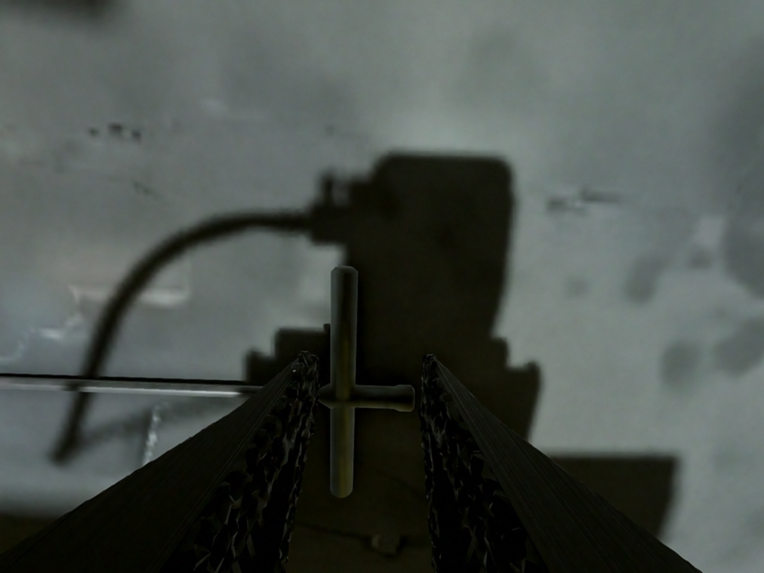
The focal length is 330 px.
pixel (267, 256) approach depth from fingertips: 2.4 cm.
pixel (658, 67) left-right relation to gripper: Right.
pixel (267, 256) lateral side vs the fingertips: Left.
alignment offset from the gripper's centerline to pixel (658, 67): 8.3 cm to the right, then 8.0 cm up.
